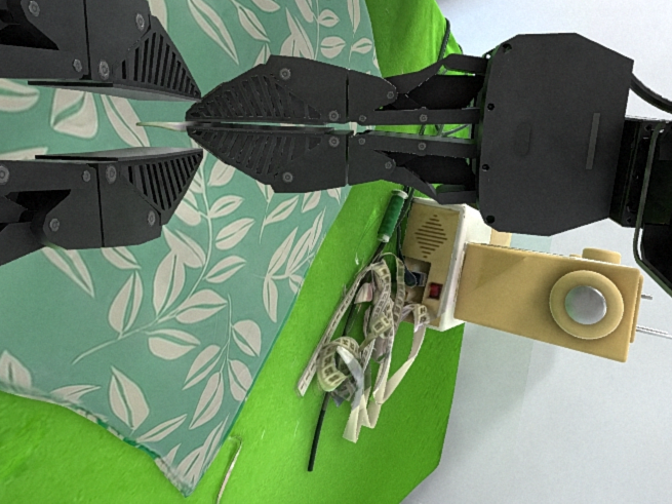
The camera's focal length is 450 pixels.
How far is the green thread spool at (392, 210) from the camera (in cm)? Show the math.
Real size ≈ 6.8 cm
Edge pixels: (379, 241), (401, 190)
Size in the image = sqrt((401 - 379)^2 + (241 - 190)^2) = 56 px
Depth = focal length * real size / size in the image = 450 * 6.8 / 56 = 54.6 cm
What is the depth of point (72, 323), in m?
0.232
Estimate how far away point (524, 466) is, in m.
0.949
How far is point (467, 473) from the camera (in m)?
0.987
